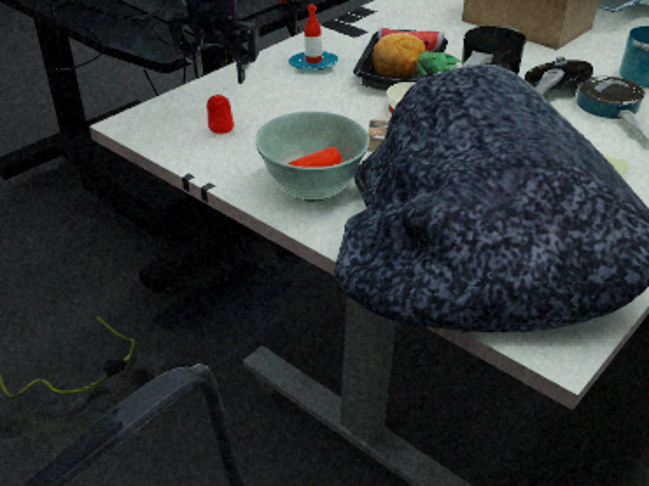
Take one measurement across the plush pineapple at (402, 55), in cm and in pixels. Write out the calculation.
Real span ≈ 15.2 cm
Opposite edges: (373, 55), (454, 55)
Apparent span = 454 - 373 = 81 px
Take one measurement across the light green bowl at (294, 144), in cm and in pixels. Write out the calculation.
Real span ≈ 14.0 cm
Opposite edges: (262, 157), (362, 157)
Apparent span = 362 - 262 = 100 px
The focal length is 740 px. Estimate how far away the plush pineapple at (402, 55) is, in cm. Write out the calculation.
Distance from the camera = focal length · real span / apparent span = 740 · 15.2 / 81 = 138.9 cm
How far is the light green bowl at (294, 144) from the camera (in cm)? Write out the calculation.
Distance from the camera = focal length · real span / apparent span = 740 · 14.0 / 100 = 103.6 cm
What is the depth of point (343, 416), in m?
1.594
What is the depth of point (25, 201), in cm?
245.3
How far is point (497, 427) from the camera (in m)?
1.742
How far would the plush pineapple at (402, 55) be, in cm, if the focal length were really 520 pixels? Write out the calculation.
Distance from the camera = focal length · real span / apparent span = 520 · 15.2 / 81 = 97.6 cm
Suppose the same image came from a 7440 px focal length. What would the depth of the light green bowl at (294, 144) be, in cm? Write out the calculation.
Distance from the camera = focal length · real span / apparent span = 7440 · 14.0 / 100 = 1041.6 cm
